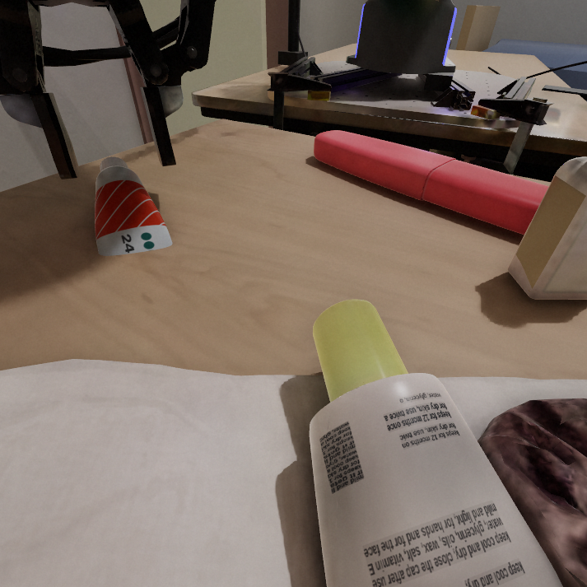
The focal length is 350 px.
Input: What's the camera's distance to pixel (437, 193)?
Output: The camera depth at pixel (437, 193) is 0.213 m.
Input: which is deeper the red case at pixel (451, 192) or pixel (277, 348)
Output: Given the red case at pixel (451, 192) and pixel (277, 348), the farther one from the lens is the red case at pixel (451, 192).
Input: Along the viewing direction, how far away is pixel (492, 144)?
Output: Along the camera's viewing axis, pixel (492, 144) is 0.512 m out.
Input: please estimate depth for pixel (211, 418)
Output: Pixel (211, 418) sits 0.106 m from the camera.
Input: how far away is pixel (161, 494) from the camera in this shot
Output: Pixel (161, 494) is at a depth of 0.090 m.
Input: What distance separates pixel (222, 375) from the camera?
Output: The camera's distance to pixel (222, 375) comes out to 0.117 m.
Input: Give me the range from the camera to pixel (300, 516).
Output: The estimated depth of pixel (300, 516) from the camera is 0.086 m.
